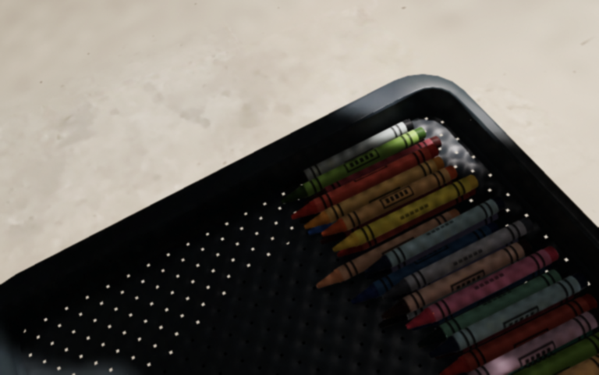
The photo places the crayon at (537, 348) at a depth of 263 millimeters.
Point (122, 258) is at a depth of 328 millimeters.
From where the picture was taken, point (541, 198) is about 304 millimeters away.
Between point (271, 182) and point (276, 347), the one that lies farther from the camera is point (271, 182).
Straight-line distance, the crayon at (537, 348) to point (276, 347): 127 millimeters.
From the viewpoint of this photo, point (246, 250) is 330 millimeters away.
The range from the camera to point (12, 363) is 309 millimeters.
Seen from the camera, point (549, 301) lies at a depth of 274 millimeters.
